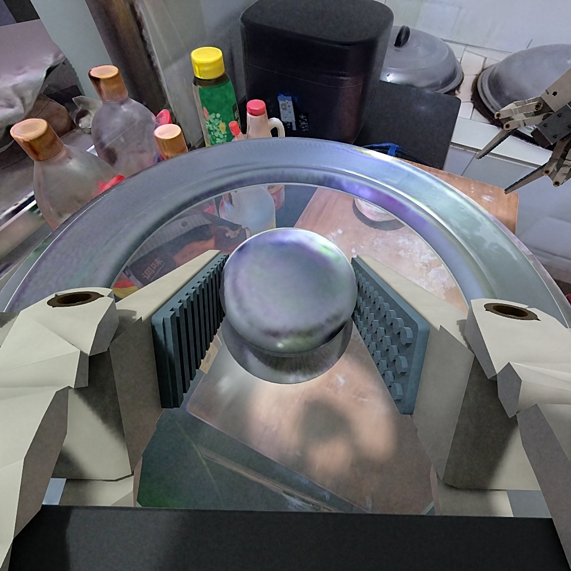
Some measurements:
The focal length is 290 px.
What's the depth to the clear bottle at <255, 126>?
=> 44.2 cm
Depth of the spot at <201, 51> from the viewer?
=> 47.8 cm
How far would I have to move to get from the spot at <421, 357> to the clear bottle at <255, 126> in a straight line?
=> 47.1 cm
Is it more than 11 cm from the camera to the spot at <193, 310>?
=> No
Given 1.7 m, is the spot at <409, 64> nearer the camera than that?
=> Yes
